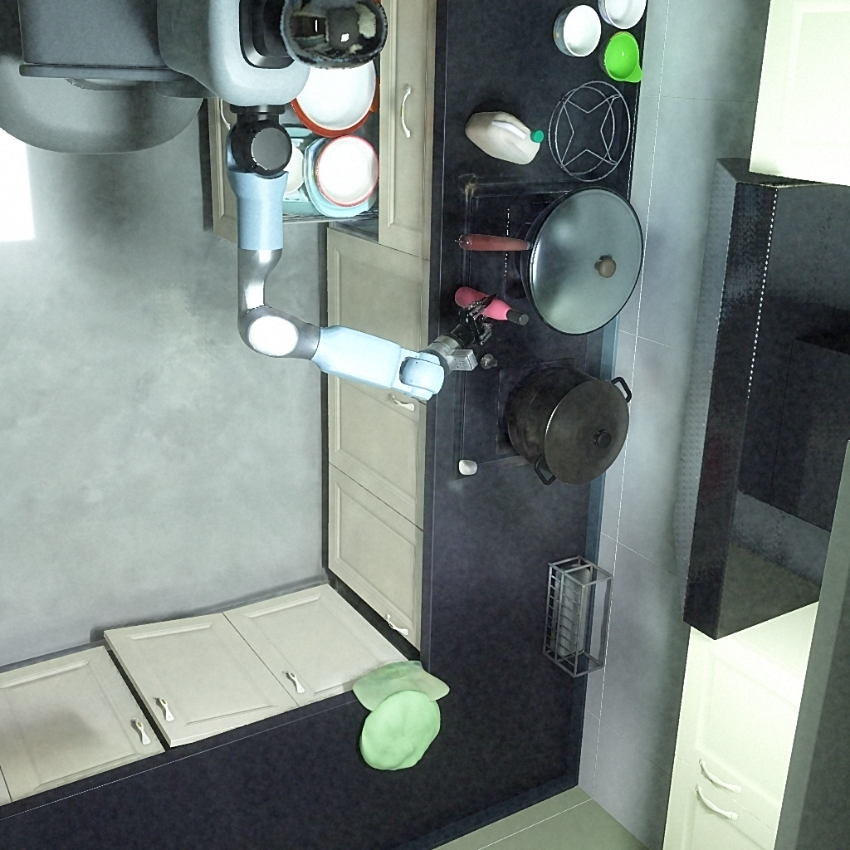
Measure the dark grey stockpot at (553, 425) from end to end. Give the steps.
Physical size ≈ 30.5 cm
Endpoints: (508, 419), (626, 436)
Size in pixels = √((626 - 508)² + (436 - 419)²) = 119 px
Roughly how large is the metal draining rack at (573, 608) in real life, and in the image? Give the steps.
Physical size ≈ 34.6 cm
Endpoints: (572, 677), (582, 556)
Size in pixels = √((582 - 572)² + (677 - 556)²) = 121 px
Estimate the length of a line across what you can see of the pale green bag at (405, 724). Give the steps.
Physical size ≈ 28.3 cm
Endpoints: (397, 662), (411, 766)
Size in pixels = √((411 - 397)² + (766 - 662)²) = 105 px
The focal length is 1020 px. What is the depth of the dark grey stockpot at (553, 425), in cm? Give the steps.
Distance from the camera = focal length · physical size / size in pixels = 1020 · 30.5 / 119 = 261.4 cm
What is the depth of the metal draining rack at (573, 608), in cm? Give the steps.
Distance from the camera = focal length · physical size / size in pixels = 1020 · 34.6 / 121 = 291.7 cm
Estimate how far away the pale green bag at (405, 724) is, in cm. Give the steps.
Distance from the camera = focal length · physical size / size in pixels = 1020 · 28.3 / 105 = 274.9 cm
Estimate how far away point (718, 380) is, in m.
1.944
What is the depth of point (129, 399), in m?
2.920
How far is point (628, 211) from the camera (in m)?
2.464
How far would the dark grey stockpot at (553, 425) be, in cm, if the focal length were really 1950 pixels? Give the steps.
Distance from the camera = focal length · physical size / size in pixels = 1950 · 30.5 / 119 = 499.8 cm
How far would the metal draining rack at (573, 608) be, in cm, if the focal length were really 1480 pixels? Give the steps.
Distance from the camera = focal length · physical size / size in pixels = 1480 · 34.6 / 121 = 423.2 cm
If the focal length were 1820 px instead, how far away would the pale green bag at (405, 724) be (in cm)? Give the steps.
Distance from the camera = focal length · physical size / size in pixels = 1820 · 28.3 / 105 = 490.5 cm
